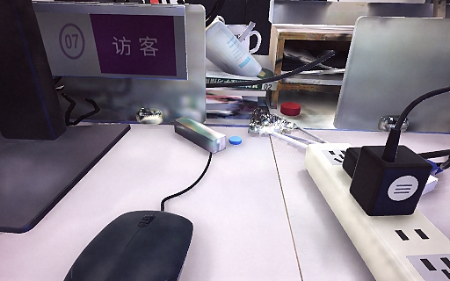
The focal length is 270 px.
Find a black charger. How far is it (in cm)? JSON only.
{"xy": [385, 168], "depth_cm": 17.9}
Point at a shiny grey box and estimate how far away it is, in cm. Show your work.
Location: (199, 137)
Endpoints: (195, 143), (204, 124)
Apparent span = √((204 − 195)² + (143 − 124)²) = 21 px
True span ≈ 2.9 cm
Distance = focal length × true span / apparent span = 270 × 2.9 / 21 = 37.3 cm
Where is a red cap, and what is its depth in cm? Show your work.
Location: (286, 108)
Endpoints: (280, 108), (300, 108)
Apparent span = 300 − 280 = 20 px
True span ≈ 3.2 cm
Distance = focal length × true span / apparent span = 270 × 3.2 / 20 = 43.2 cm
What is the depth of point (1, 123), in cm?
33.8
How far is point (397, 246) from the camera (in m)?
0.174
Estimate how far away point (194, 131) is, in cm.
35.1
